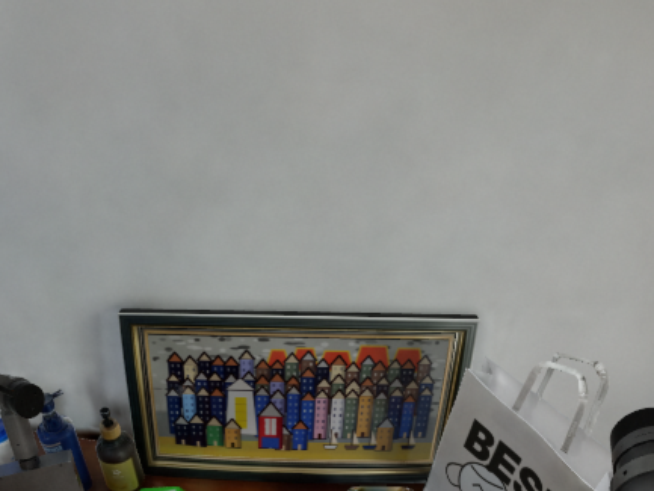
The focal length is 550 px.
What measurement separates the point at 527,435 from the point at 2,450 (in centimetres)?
85.0

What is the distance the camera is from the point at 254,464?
0.974m

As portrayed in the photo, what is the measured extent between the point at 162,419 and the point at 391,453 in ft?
1.437

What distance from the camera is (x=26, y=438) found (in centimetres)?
71.5

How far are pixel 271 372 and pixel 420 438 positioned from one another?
31.4 centimetres

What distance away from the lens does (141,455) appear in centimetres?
94.2

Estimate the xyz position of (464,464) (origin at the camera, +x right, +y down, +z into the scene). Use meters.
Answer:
(0.228, 0.340, 0.814)

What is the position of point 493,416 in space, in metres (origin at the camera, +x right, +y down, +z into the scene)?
(0.246, 0.239, 0.751)

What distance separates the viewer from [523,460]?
71.4 cm

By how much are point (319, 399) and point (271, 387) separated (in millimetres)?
89

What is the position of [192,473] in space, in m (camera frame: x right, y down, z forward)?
(-0.249, 0.431, 0.957)

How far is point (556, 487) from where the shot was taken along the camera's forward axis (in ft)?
2.147

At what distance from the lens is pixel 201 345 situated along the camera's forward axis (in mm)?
910

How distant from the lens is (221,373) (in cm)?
92.6

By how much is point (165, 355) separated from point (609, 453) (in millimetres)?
727

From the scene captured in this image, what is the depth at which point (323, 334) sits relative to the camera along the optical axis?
3.008 feet

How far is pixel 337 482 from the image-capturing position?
38.39 inches

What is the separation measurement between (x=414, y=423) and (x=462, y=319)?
22.4cm
